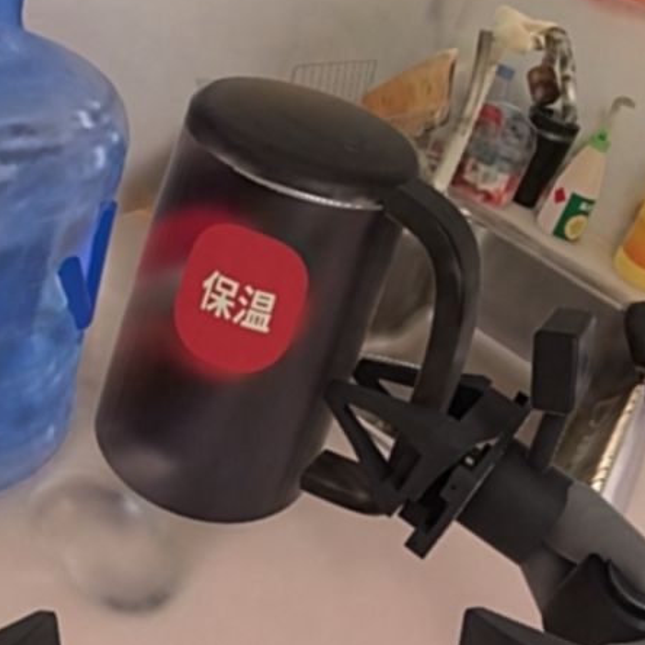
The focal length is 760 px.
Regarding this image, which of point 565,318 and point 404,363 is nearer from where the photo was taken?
point 565,318

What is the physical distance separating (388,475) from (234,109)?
213 mm

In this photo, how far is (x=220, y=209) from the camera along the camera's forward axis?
36.2 cm

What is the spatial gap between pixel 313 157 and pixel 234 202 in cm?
4.4

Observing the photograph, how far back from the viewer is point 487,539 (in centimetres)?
39.1

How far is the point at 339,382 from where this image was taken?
1.379 ft

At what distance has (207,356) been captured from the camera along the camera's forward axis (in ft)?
1.299

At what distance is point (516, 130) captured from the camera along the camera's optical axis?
1.051 meters

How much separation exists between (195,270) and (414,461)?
152 mm

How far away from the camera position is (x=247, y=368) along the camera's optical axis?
1.302 feet

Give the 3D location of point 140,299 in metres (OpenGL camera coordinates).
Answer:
(-0.103, 0.012, -0.418)

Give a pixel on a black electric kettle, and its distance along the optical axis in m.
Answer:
(202,404), 0.411 m

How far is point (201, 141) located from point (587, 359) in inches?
8.58

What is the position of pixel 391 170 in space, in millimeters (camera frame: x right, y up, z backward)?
(35, 75, -368)

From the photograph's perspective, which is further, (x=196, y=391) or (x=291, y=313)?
(x=196, y=391)

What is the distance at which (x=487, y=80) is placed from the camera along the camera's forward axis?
94.4cm

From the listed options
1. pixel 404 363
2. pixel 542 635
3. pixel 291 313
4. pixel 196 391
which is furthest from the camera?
pixel 404 363

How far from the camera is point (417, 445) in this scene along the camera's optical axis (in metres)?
0.382
